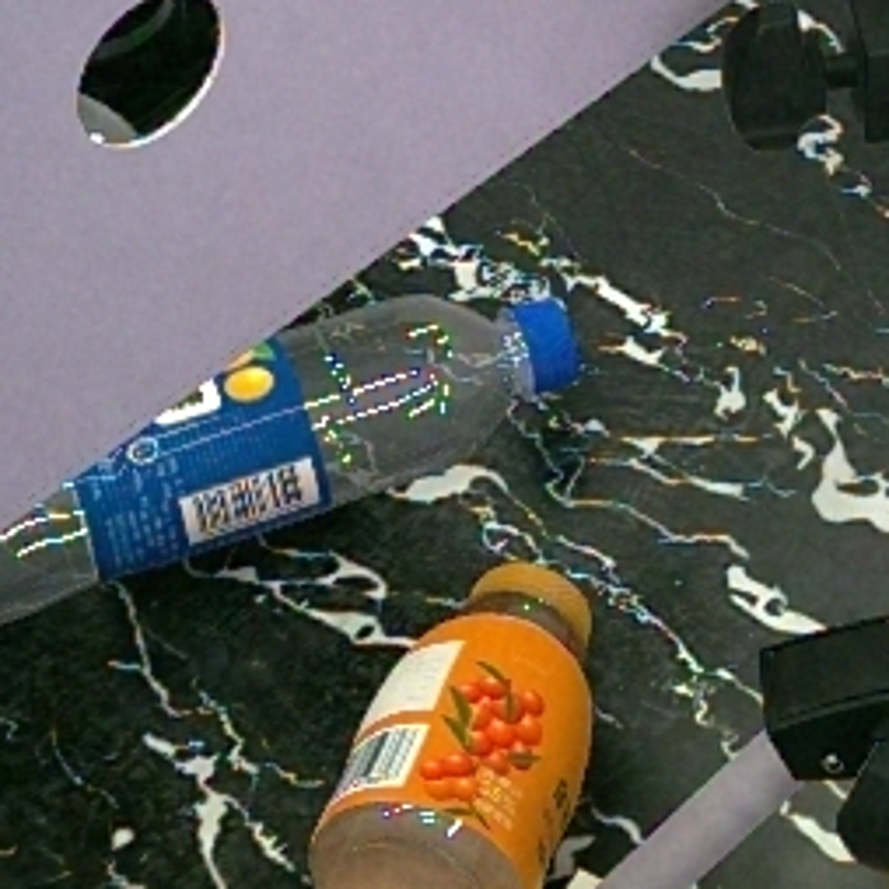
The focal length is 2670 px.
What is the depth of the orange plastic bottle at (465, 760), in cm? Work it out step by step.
Physical span ≈ 6.5 cm
Endpoints: (364, 720), (576, 804)
Span in pixels = sqrt((576 - 364)^2 + (804 - 720)^2) = 228 px
Depth = focal length * physical span / span in pixels = 2670 * 6.5 / 228 = 76.1 cm
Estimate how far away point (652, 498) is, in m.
0.89
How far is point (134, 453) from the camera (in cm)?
83.2
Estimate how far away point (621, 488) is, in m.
0.90
